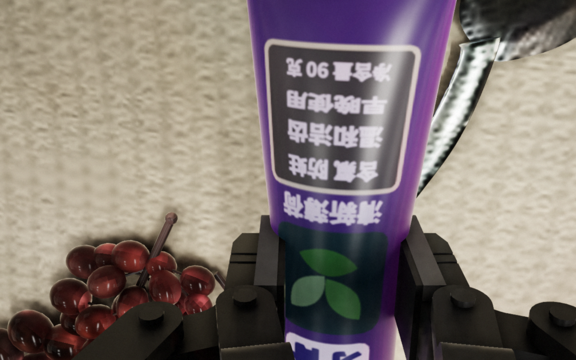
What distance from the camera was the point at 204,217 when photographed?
24.8 centimetres

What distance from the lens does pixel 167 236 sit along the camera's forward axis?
9.67 inches

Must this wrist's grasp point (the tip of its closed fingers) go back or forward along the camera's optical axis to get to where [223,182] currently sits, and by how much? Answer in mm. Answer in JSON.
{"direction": "forward", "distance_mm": 73}

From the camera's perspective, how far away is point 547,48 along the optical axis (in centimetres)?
19.2

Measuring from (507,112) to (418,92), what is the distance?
89mm

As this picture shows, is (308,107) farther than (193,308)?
No

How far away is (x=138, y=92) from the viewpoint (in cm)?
23.0

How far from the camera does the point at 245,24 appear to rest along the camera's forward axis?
214 millimetres

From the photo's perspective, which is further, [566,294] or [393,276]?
[566,294]

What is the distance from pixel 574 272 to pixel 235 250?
144 mm

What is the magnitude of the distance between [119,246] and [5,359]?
0.079m

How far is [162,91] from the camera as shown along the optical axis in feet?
0.751

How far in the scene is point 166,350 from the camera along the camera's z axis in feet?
0.388

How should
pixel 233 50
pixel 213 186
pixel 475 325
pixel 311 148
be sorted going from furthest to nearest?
1. pixel 213 186
2. pixel 233 50
3. pixel 311 148
4. pixel 475 325

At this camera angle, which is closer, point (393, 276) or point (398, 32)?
point (398, 32)

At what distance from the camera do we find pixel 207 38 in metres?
0.218

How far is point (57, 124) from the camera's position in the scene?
241mm

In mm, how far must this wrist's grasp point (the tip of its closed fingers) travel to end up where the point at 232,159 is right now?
82

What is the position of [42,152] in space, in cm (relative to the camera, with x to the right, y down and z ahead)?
(-9.7, -1.1, 24.7)

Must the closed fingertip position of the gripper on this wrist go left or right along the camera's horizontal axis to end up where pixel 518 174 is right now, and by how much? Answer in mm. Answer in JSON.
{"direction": "right", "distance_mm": 68}

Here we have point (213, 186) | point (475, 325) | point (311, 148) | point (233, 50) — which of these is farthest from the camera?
point (213, 186)

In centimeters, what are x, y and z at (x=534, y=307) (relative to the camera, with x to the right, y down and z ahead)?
(5.0, 2.6, 12.6)

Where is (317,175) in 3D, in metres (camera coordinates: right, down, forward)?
(0.007, -0.001, 0.142)

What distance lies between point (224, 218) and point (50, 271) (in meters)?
0.085

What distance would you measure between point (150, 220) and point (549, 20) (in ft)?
0.531

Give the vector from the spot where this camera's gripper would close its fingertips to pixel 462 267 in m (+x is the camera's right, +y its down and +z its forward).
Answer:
(0.054, 0.013, 0.073)

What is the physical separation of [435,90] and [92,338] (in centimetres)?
18.0
